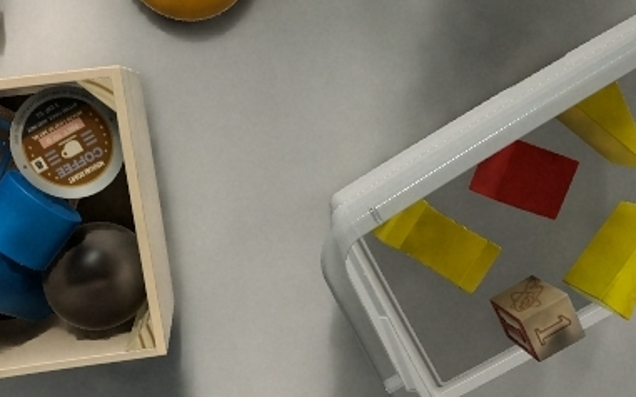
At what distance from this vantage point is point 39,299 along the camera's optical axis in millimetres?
226

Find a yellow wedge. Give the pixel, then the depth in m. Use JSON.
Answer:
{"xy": [620, 276], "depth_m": 0.299}

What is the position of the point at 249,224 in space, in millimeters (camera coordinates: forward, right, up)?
(277, -41, -15)

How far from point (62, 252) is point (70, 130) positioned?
0.190 feet

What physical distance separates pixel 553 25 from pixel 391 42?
9.4 cm

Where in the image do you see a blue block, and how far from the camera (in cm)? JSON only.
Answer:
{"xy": [27, 219], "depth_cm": 19.5}

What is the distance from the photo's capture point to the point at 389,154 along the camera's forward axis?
0.947ft

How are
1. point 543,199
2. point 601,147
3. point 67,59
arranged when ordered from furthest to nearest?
point 601,147
point 543,199
point 67,59

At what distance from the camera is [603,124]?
0.911 feet

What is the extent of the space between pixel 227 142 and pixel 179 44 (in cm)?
5.9

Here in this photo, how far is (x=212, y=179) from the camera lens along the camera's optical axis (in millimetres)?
267

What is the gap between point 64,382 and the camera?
0.886 ft

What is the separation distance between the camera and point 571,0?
0.295 m

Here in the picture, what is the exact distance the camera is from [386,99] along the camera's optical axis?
11.08 inches

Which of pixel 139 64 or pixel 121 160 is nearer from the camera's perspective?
pixel 121 160

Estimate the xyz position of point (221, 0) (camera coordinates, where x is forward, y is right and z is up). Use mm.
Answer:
(238, -50, 100)

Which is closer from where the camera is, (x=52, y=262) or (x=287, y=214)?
(x=52, y=262)

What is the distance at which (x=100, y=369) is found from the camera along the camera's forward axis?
0.898ft

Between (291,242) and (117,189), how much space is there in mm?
104
